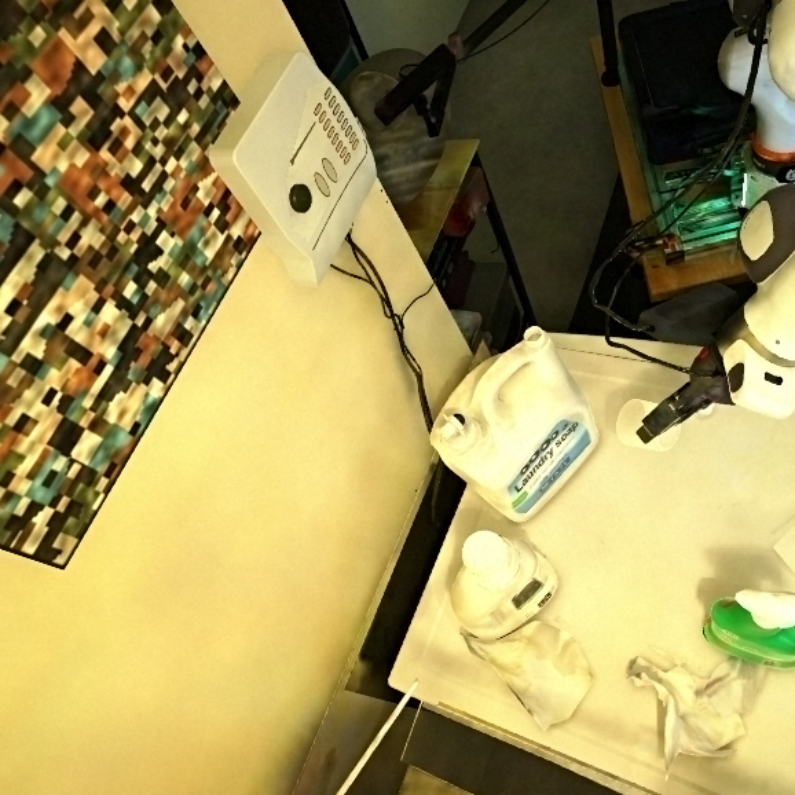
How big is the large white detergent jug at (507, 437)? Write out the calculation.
Physical span ≈ 22.2 cm
Edges: (465, 480), (570, 375)
Apparent span = √((570 - 465)² + (480 - 375)²) = 148 px
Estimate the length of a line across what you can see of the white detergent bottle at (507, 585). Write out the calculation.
Physical span ≈ 15.3 cm
Edges: (456, 617), (547, 561)
Apparent span = √((547 - 456)² + (617 - 561)²) = 107 px
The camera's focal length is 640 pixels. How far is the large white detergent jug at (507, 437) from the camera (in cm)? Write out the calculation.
Depth = focal length · physical span / apparent span = 640 · 22.2 / 148 = 96.0 cm
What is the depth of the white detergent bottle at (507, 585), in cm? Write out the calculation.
Depth = focal length · physical span / apparent span = 640 · 15.3 / 107 = 91.5 cm
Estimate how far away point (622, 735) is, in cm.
86.7
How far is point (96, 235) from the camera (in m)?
0.556
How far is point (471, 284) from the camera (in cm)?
203.7
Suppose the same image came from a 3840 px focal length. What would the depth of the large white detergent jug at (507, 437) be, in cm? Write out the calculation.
Depth = focal length · physical span / apparent span = 3840 · 22.2 / 148 = 576.0 cm
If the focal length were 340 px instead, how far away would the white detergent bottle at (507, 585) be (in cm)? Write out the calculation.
Depth = focal length · physical span / apparent span = 340 · 15.3 / 107 = 48.6 cm
